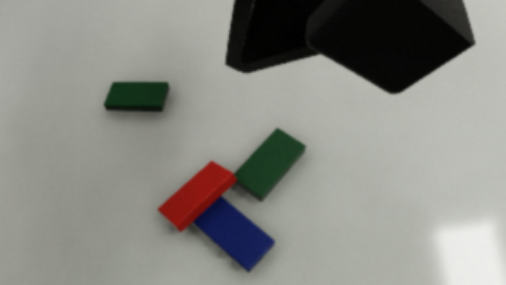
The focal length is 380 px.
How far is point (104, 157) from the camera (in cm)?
22.3
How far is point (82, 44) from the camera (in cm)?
26.9
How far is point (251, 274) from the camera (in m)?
0.193
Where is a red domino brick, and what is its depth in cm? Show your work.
Location: (180, 206)
Endpoints: (168, 221), (225, 169)
Size in pixels = sqrt((225 - 168)**2 + (221 - 169)**2) = 77 px
True size ~ 4.2 cm
Distance = focal length * true size / size in pixels = 380 * 4.2 / 77 = 20.7 cm
